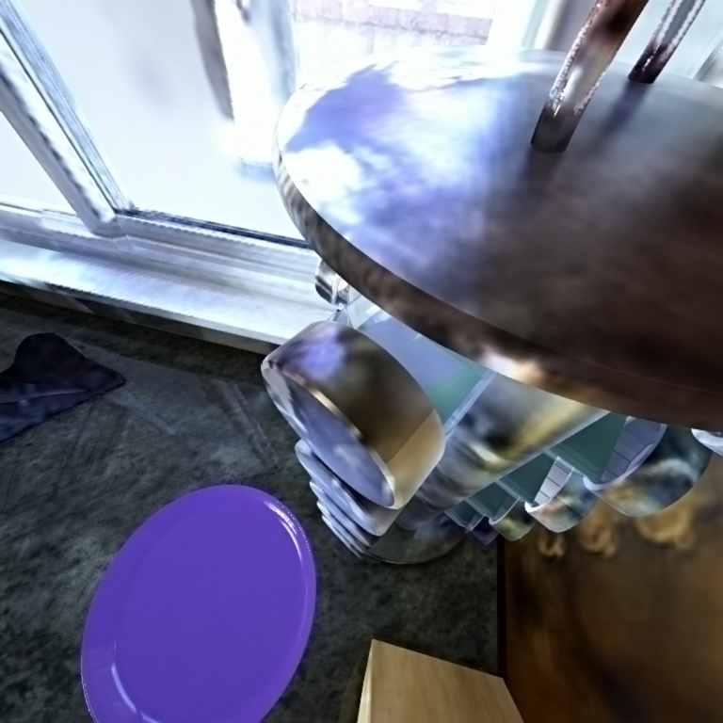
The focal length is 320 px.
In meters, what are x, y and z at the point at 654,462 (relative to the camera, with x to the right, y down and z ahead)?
(0.106, 0.037, 0.115)

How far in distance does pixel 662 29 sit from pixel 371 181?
0.09 meters

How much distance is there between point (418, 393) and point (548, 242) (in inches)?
1.33

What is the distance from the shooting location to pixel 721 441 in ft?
0.30

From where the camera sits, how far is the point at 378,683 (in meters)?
0.22

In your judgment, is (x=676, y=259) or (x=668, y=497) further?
(x=668, y=497)

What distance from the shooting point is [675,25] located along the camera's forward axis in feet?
0.27

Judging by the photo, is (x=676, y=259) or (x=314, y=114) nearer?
(x=676, y=259)

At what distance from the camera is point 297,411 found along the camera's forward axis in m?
0.07

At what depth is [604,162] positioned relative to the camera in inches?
2.45

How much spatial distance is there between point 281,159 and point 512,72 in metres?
0.07

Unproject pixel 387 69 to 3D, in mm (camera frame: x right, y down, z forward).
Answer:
(8, -91, 99)

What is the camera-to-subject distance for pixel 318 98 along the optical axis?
8.6 cm

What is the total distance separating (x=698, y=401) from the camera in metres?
0.04

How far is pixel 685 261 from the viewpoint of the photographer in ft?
0.17

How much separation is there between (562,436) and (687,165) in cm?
7.0
